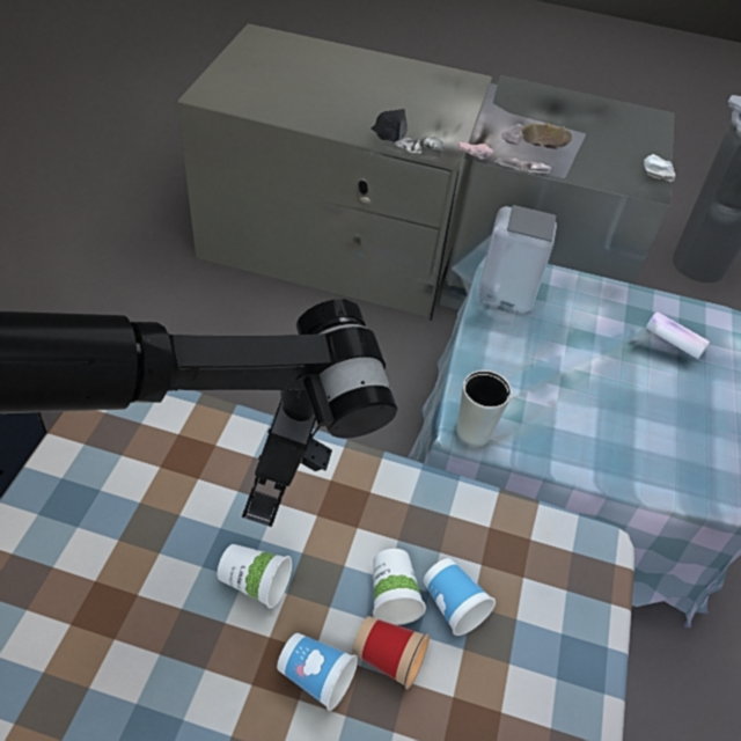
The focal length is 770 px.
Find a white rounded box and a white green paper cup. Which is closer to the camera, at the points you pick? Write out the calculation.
White rounded box: at (503, 285), depth ≈ 152.2 cm
White green paper cup: at (240, 572), depth ≈ 102.0 cm
Comparison: 102.0 < 152.2
Closer to the camera: white green paper cup
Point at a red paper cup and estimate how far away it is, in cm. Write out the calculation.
Pixel: (395, 650)
Opposite edges: (381, 671), (397, 625)
Span in pixels = sqrt((397 - 381)^2 + (671 - 625)^2) = 49 px
True span ≈ 5.9 cm
Depth = focal length * true span / span in pixels = 770 * 5.9 / 49 = 92.7 cm
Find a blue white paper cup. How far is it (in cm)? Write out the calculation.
Pixel: (446, 582)
Opposite edges: (428, 570), (480, 622)
Span in pixels = sqrt((480 - 428)^2 + (622 - 570)^2) = 74 px
True span ≈ 10.1 cm
Depth = focal length * true span / span in pixels = 770 * 10.1 / 74 = 105.1 cm
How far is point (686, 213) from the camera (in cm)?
243.6
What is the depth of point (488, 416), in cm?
126.2
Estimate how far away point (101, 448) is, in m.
1.189
